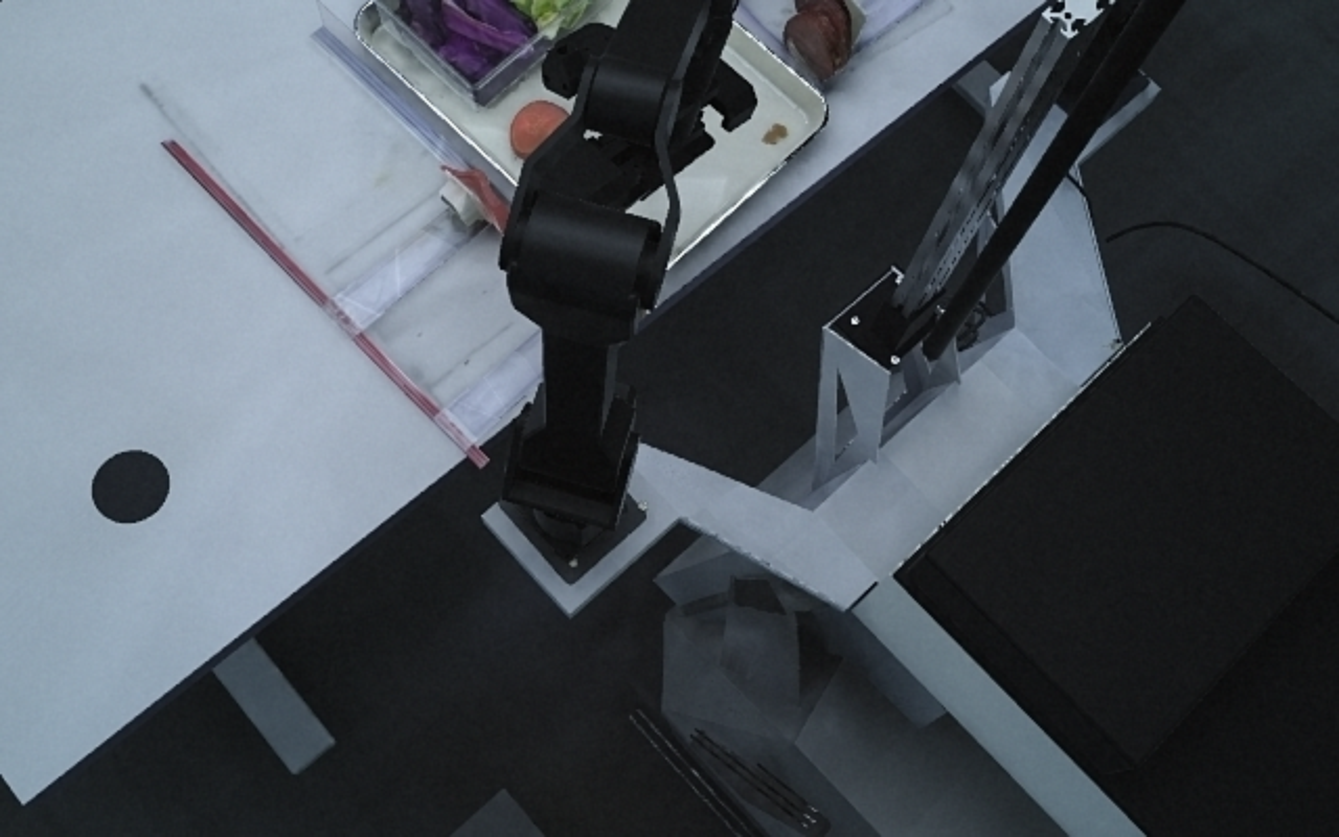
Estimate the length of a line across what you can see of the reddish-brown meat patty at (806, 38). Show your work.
Actual size ~ 6.3 cm
Edges: (793, 14), (828, 77)
Size in pixels = sqrt((828 - 793)**2 + (77 - 14)**2) = 72 px
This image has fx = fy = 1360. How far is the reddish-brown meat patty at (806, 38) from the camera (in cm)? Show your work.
Depth = focal length * actual size / size in pixels = 1360 * 6.3 / 72 = 119.0 cm
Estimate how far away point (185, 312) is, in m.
1.121
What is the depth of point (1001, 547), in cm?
97.2
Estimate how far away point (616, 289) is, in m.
0.682
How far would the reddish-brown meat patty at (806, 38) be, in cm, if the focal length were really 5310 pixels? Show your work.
Depth = focal length * actual size / size in pixels = 5310 * 6.3 / 72 = 464.6 cm
